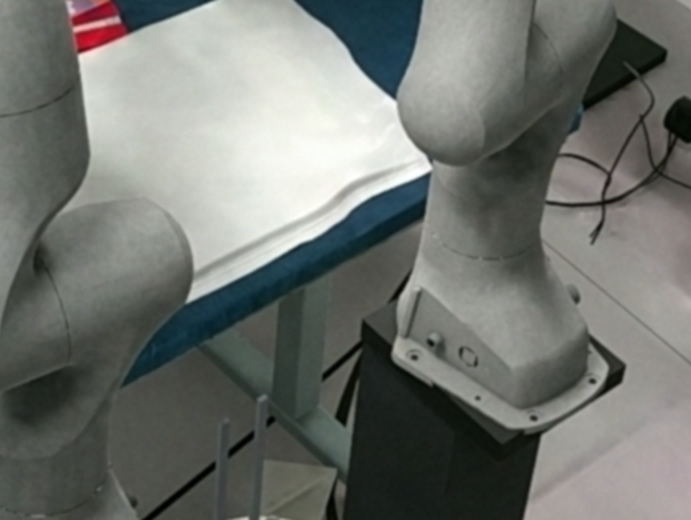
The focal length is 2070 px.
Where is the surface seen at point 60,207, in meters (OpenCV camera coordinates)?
(-0.204, -0.038, 1.491)

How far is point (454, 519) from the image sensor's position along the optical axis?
84.84 inches

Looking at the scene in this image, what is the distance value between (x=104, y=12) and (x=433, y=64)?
74.0 centimetres

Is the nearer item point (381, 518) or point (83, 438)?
point (83, 438)

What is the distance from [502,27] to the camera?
5.704 feet

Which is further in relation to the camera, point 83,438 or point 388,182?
point 388,182

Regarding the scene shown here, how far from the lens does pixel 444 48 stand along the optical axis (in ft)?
5.736

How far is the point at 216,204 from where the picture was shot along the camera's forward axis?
2175 millimetres

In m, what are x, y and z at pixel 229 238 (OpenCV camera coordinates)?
(-0.119, -0.023, 2.140)

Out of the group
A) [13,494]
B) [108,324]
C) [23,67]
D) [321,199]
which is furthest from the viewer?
[321,199]

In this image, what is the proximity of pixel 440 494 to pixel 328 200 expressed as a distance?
331 mm

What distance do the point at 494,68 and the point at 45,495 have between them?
1.675 ft

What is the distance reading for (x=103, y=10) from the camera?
2.393 meters

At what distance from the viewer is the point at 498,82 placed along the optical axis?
1745 mm

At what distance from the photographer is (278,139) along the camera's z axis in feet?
7.397

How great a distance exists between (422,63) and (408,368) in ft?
1.223

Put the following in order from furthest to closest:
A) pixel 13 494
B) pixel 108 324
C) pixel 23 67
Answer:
pixel 13 494 > pixel 108 324 > pixel 23 67

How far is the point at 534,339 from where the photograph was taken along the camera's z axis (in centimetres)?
195.3

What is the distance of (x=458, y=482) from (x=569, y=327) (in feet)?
0.760

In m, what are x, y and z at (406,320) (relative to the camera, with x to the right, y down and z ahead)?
(0.059, 0.059, 2.012)

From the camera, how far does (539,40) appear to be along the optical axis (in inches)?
70.30

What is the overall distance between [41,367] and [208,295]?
54.9 cm
